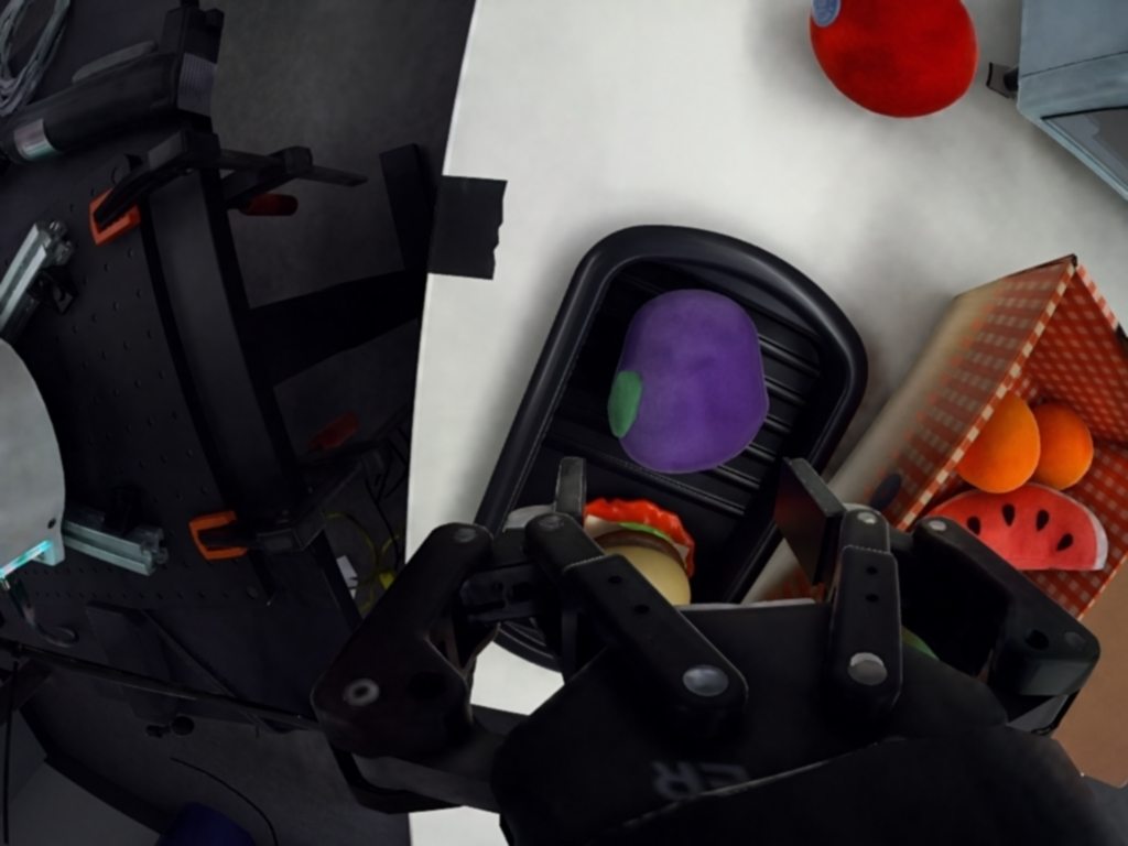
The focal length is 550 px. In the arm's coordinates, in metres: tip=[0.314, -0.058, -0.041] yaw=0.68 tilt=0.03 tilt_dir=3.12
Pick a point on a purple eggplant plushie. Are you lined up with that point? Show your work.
Purple eggplant plushie: at (709, 391)
Where the gripper would land: (661, 426)
Gap right in the picture ≈ 0.019 m
Gap up in the picture ≈ 0.016 m
Picture right, in the arm's axes = (cos(yaw), sin(yaw)) = (cos(0.68), sin(0.68)) = (0.778, 0.629)
Picture up, in the arm's axes = (-sin(yaw), cos(yaw)) = (-0.629, 0.778)
Move = gap right × picture right + gap up × picture up = 0.019 × (0.778, 0.629) + 0.016 × (-0.629, 0.778) = (0.005, 0.024) m
New position = tip + move = (0.314, -0.058) + (0.005, 0.024) = (0.319, -0.034) m
Length of the move = √(0.005² + 0.024²) = 0.025 m
Lined up (within 0.02 m)? 0.025 ≥ 0.02, so no
